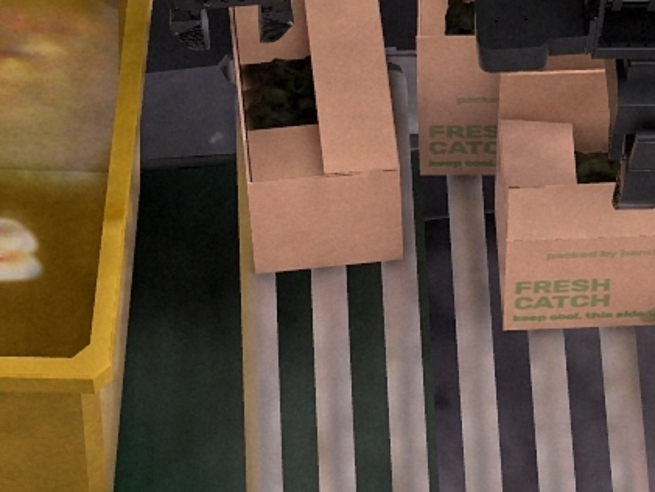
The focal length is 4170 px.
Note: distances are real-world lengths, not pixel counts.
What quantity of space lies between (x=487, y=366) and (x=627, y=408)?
0.361ft

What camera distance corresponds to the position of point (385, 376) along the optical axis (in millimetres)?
3280

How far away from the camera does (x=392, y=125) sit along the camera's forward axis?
3064 mm

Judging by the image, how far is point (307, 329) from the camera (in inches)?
130.18

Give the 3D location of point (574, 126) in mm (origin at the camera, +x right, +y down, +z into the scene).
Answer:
(183, -88, 3078)

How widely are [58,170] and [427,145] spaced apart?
377mm

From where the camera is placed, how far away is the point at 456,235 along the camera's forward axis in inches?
124.40

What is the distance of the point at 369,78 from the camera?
3085 mm

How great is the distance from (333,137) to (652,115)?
0.320 metres

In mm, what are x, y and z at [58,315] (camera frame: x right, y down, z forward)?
(-214, 55, 3315)

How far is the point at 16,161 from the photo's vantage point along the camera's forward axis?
11.091 ft

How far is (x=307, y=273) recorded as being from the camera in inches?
131.32

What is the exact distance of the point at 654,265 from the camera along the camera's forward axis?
119.57 inches

